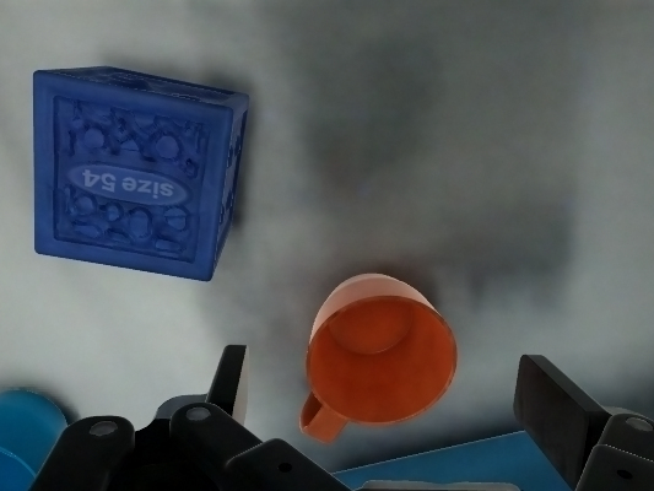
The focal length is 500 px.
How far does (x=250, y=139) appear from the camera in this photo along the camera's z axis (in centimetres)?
19.1

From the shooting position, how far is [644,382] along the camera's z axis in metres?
0.241

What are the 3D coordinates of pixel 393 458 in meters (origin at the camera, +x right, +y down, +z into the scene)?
(0.033, 0.105, 0.250)

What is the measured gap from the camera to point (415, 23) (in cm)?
18.0

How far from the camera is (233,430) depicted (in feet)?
0.337

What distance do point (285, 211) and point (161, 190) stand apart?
0.067m

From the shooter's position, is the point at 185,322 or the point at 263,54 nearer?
the point at 263,54

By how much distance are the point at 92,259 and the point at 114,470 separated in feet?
0.241

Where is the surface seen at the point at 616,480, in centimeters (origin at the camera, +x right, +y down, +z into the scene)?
(5.1, 4.1, 8.9)

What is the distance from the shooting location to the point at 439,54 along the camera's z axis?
18.4cm

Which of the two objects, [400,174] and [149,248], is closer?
[149,248]

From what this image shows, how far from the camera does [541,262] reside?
216 mm

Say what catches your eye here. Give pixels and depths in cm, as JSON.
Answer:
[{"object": "blue building block", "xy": [176, 144], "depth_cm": 13.9}, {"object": "orange mug", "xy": [406, 365], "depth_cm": 21.3}]

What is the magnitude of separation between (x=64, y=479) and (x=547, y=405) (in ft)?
0.396

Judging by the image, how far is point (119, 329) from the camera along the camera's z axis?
217 millimetres

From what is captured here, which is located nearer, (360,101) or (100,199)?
(100,199)

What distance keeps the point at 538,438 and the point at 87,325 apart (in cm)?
17.9

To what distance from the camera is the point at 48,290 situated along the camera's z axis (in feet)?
0.685
